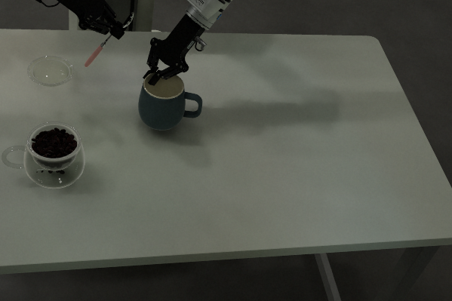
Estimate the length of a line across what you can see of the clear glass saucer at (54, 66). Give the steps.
Actual span ≈ 9.3 cm
Edge pixels: (27, 71), (74, 71)
Apparent span = 74 - 27 = 47 px
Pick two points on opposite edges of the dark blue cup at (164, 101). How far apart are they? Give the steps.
Actual span ≈ 12.2 cm
Edge pixels: (138, 98), (202, 107)
Apparent span = sqrt((202 - 138)^2 + (107 - 98)^2) = 65 px
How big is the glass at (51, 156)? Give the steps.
Actual span ≈ 11.2 cm
Edge pixels: (27, 175), (79, 135)
Apparent span = sqrt((79 - 27)^2 + (175 - 135)^2) = 66 px
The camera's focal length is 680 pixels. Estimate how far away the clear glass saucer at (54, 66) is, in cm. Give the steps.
Distance from the camera = focal length * actual span / apparent span = 680 * 9.3 / 47 = 134.6 cm
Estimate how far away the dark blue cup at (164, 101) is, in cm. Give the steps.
Distance from the camera = focal length * actual span / apparent span = 680 * 12.2 / 65 = 127.6 cm
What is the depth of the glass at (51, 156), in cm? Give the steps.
Distance from the camera = focal length * actual span / apparent span = 680 * 11.2 / 66 = 115.4 cm
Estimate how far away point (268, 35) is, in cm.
161.8
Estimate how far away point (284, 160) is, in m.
1.35
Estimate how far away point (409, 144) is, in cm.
144.6
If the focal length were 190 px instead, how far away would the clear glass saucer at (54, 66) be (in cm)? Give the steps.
Distance from the camera = focal length * actual span / apparent span = 190 * 9.3 / 47 = 37.6 cm
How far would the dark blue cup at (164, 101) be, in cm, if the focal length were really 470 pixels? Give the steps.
Distance from the camera = focal length * actual span / apparent span = 470 * 12.2 / 65 = 88.2 cm
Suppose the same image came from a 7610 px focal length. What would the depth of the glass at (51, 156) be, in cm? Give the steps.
Distance from the camera = focal length * actual span / apparent span = 7610 * 11.2 / 66 = 1291.4 cm
